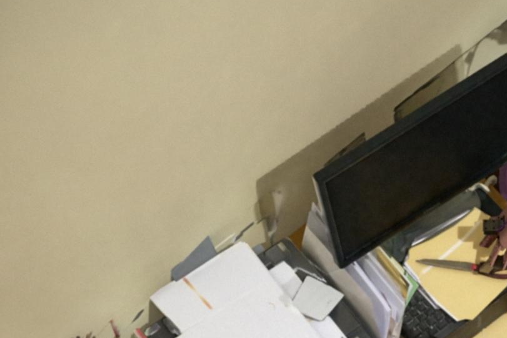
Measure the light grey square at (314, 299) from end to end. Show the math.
Physical size ≈ 8.2 cm
Edges: (298, 291), (333, 308)
Size in the image = sqrt((333 - 298)^2 + (308 - 291)^2) = 39 px
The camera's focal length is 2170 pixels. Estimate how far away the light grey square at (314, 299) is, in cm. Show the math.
Distance from the camera = focal length * physical size / size in the image = 2170 * 8.2 / 39 = 456.3 cm
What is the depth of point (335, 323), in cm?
441.7
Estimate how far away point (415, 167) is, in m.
4.316
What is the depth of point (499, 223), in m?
4.316
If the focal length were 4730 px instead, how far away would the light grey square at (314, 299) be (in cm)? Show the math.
Distance from the camera = focal length * physical size / size in the image = 4730 * 8.2 / 39 = 994.5 cm
